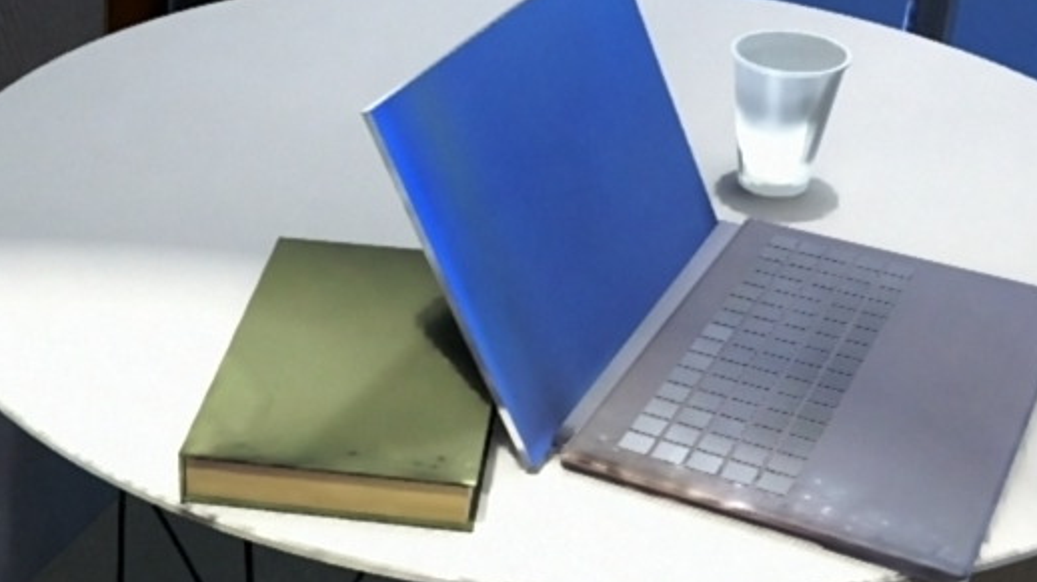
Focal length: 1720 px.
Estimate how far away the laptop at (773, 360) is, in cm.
84.5
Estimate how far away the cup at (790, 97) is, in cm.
118.8
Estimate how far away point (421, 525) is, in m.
0.841
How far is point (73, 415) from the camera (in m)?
0.924
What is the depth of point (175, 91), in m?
1.315
